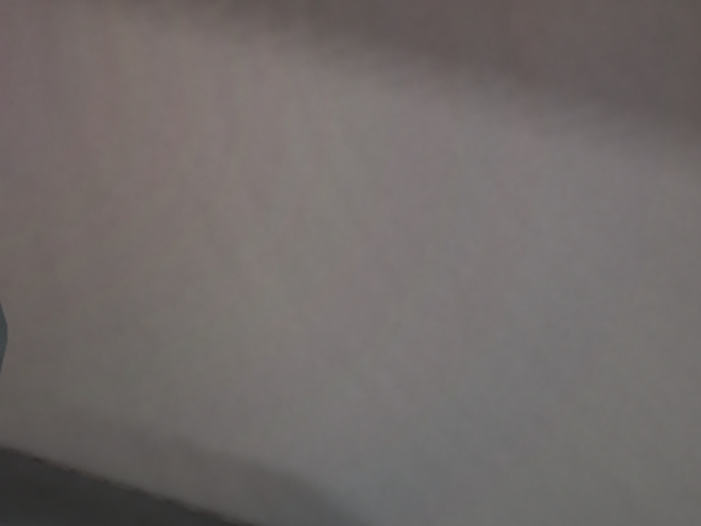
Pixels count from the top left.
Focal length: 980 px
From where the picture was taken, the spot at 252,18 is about 99.4 cm away.
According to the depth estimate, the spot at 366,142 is 97.5 cm from the camera.
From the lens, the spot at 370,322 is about 96.4 cm away.
